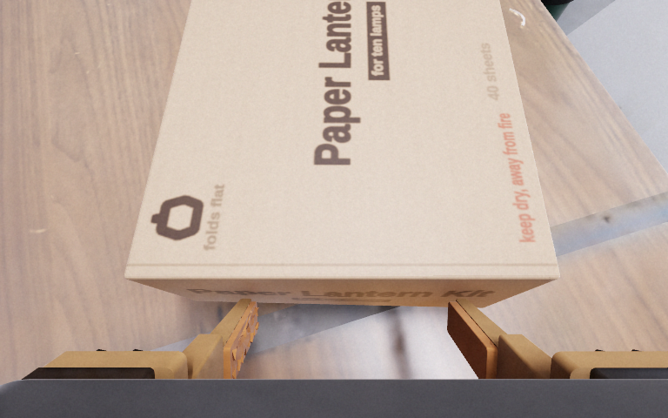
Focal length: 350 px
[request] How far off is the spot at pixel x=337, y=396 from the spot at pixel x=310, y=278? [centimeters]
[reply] Looks like 6 centimeters.
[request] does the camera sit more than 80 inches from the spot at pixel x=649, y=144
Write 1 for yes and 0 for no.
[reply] 0
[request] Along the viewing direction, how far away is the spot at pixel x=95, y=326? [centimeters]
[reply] Approximately 20 centimeters.
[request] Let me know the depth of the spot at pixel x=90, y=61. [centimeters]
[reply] Estimated at 27 centimeters.
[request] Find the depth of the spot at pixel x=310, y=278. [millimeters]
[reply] About 112 millimeters from the camera.
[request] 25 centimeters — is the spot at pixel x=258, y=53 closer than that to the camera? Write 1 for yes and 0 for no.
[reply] 1
